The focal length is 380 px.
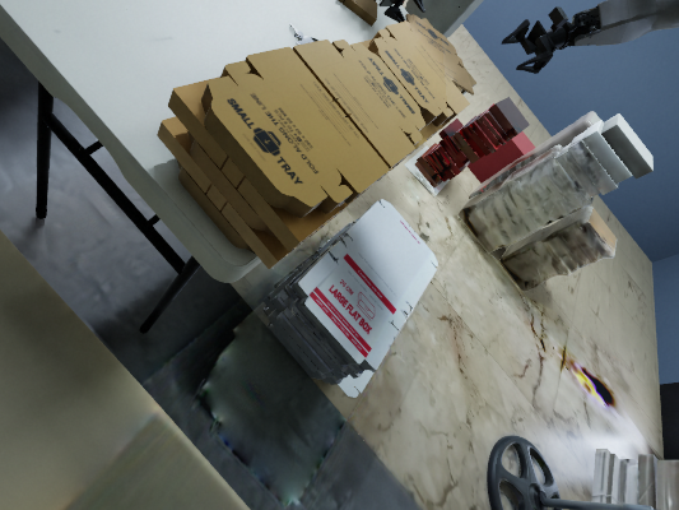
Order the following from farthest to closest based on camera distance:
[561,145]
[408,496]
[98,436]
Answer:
[561,145] > [408,496] > [98,436]

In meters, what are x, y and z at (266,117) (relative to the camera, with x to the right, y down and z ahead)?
(-0.098, -0.184, 0.499)

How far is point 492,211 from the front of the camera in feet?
7.618

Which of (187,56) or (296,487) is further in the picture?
(296,487)

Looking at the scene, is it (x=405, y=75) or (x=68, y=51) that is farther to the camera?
(x=405, y=75)

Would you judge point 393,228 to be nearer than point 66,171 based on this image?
No

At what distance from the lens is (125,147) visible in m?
0.527

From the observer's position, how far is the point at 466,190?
2.682 meters

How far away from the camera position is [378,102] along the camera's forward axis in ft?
2.267

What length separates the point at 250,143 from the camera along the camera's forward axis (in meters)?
0.463

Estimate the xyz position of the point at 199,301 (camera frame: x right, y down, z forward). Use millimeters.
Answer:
(-479, 158, 1256)

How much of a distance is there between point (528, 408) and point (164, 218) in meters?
2.145

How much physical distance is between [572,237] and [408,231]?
1.246 m

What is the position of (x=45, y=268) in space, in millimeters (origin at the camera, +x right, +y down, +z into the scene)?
(-846, 38, 1033)

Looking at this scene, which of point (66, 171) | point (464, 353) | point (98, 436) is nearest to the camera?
point (98, 436)

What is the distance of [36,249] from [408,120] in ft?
3.549

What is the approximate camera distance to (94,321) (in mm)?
1052

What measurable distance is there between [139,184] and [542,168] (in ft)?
6.777

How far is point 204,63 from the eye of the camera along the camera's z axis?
686 millimetres

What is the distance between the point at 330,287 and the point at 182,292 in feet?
1.645

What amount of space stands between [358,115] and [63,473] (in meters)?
0.755

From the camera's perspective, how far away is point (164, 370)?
3.638 feet

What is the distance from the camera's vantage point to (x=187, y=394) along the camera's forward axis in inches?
44.06
